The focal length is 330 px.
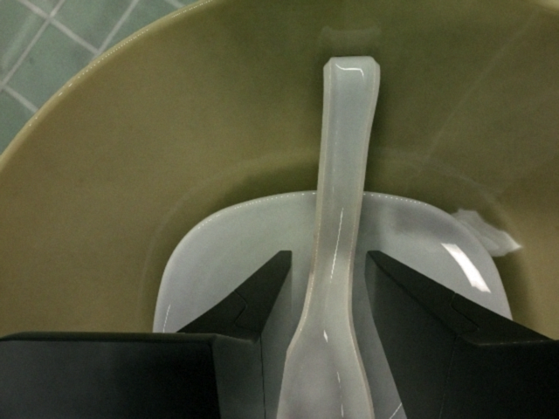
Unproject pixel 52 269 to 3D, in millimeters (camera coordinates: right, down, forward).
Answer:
(-74, 19, 107)

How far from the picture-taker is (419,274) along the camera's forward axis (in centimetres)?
8.4

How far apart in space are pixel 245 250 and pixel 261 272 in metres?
0.045

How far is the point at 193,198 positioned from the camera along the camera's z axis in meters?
0.128

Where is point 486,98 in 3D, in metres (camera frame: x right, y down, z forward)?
(0.061, -0.033, 0.096)

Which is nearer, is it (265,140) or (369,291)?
(369,291)

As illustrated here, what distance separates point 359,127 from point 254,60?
0.038 m

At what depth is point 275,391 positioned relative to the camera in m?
0.076

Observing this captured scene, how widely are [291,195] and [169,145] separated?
0.151 ft

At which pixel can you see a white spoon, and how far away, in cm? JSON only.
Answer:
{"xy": [351, 85], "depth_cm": 9.1}

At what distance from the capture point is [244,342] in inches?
1.90

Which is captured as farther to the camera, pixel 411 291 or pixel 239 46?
pixel 239 46

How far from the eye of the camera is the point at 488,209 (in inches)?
4.55

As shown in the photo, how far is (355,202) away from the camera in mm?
98

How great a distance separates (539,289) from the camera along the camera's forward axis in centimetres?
11.2

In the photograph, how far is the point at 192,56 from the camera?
0.313ft

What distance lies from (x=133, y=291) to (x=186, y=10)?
0.098 meters

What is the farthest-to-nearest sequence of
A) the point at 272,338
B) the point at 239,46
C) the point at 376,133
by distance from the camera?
1. the point at 376,133
2. the point at 239,46
3. the point at 272,338
